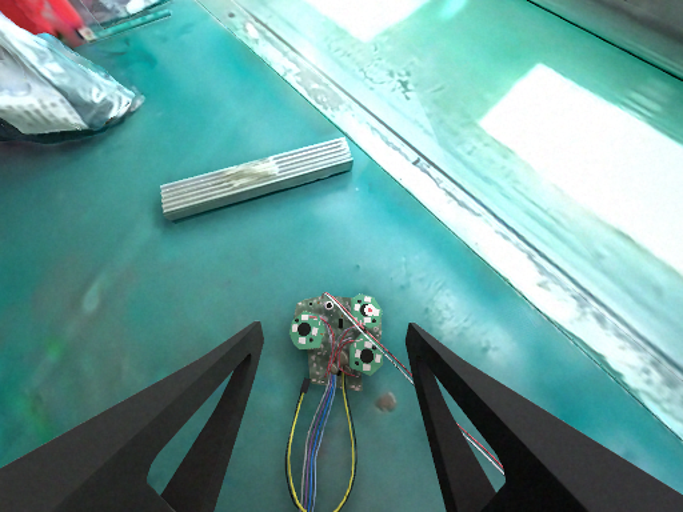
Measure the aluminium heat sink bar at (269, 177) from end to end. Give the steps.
Real size ≈ 14.0 cm
Edges: (163, 206), (350, 155)
Size in pixels = √((350 − 163)² + (206 − 155)²) = 194 px
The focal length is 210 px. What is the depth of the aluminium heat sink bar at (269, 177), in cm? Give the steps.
Depth = focal length × real size ÷ size in pixels = 210 × 14.0 ÷ 194 = 15.2 cm
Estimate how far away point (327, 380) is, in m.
0.120
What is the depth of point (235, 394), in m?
0.084
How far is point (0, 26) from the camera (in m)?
0.126
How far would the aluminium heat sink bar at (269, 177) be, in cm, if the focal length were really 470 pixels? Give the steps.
Depth = focal length × real size ÷ size in pixels = 470 × 14.0 ÷ 194 = 33.9 cm
